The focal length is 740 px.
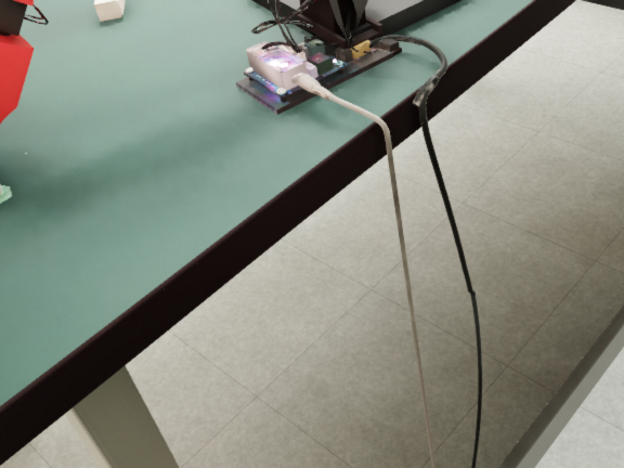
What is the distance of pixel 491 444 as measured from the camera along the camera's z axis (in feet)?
3.661

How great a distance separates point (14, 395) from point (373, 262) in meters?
1.117

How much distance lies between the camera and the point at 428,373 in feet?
4.037

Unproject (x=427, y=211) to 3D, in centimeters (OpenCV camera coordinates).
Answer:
(24.1, -4.6, 152.7)

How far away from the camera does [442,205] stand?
1534 millimetres

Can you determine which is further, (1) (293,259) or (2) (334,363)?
(1) (293,259)

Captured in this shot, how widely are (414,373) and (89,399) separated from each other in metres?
0.854

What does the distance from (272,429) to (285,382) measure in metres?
0.091

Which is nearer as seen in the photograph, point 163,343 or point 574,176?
point 163,343

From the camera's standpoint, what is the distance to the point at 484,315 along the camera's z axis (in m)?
1.301

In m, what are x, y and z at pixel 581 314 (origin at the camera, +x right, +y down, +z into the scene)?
(0.471, 0.141, 1.269)

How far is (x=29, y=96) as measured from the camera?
570 mm

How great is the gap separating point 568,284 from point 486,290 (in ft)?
0.482

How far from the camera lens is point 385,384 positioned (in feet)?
4.031

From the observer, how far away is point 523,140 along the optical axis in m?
1.653

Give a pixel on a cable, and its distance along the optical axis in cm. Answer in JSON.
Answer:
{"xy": [400, 226], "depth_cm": 53.9}

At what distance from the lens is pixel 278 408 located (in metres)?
1.227
